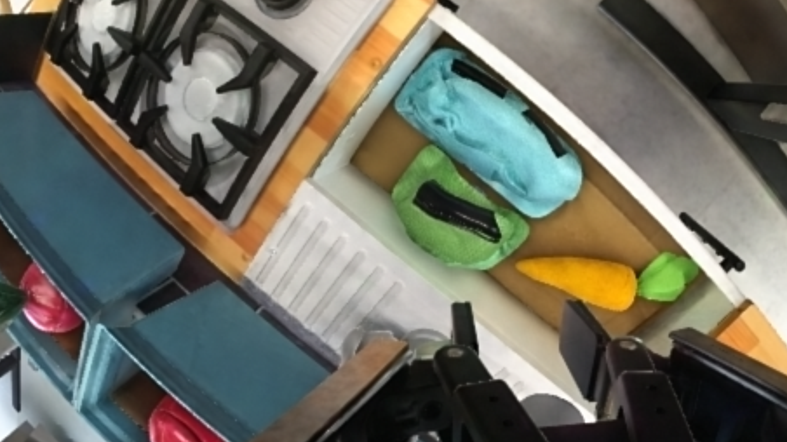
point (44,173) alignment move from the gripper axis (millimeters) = 312 to the left and 57 up
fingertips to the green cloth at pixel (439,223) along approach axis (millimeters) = 201
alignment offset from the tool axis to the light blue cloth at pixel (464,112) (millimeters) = 5 to the left and 80 up
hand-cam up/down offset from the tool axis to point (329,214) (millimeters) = 4 up
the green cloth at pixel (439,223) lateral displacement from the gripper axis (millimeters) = 24 to the left
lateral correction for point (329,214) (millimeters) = 107 to the left
